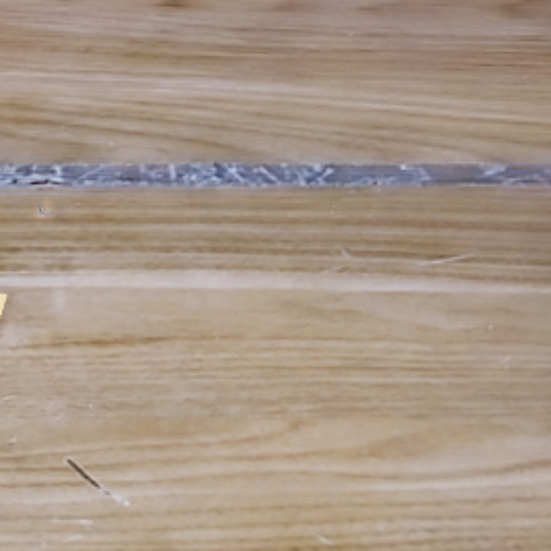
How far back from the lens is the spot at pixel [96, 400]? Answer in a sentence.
I'd say 39.7 cm.
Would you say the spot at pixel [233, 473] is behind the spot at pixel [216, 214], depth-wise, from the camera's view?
No
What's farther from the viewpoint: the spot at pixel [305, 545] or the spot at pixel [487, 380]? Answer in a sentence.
It would be the spot at pixel [487, 380].
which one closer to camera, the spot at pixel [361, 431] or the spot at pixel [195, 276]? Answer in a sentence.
That would be the spot at pixel [361, 431].
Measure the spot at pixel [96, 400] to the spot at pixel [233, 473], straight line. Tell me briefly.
~7.8 cm
